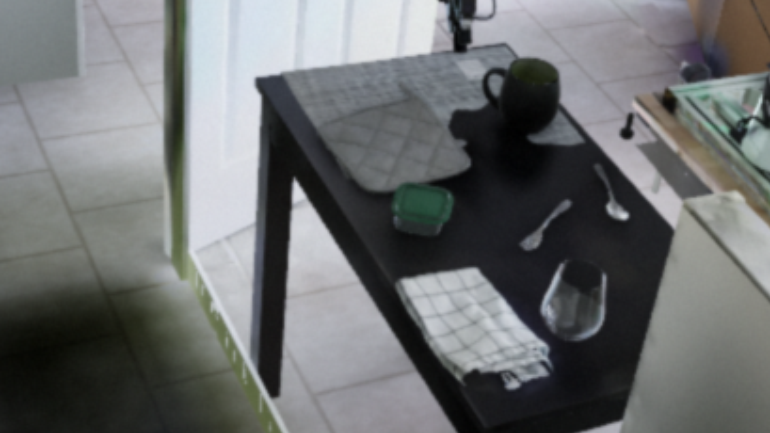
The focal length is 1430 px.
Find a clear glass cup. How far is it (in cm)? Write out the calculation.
Pixel: (578, 287)
Opposite edges: (571, 340), (576, 259)
Span in the image = √((576 − 571)² + (340 − 259)²) = 81 px
Actual span ≈ 11.7 cm
Depth = focal length × actual span / span in the image = 1430 × 11.7 / 81 = 206.6 cm
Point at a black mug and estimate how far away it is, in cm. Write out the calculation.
Pixel: (533, 78)
Opposite edges: (513, 62), (539, 133)
Span in the image = √((539 − 513)² + (133 − 62)²) = 76 px
Actual span ≈ 13.1 cm
Depth = focal length × actual span / span in the image = 1430 × 13.1 / 76 = 246.5 cm
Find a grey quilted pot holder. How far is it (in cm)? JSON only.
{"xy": [364, 140], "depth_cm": 237.5}
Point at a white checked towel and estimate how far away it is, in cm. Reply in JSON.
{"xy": [465, 313], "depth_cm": 207.0}
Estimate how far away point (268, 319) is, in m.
2.791
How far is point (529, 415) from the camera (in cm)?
194.8
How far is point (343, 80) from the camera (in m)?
2.539
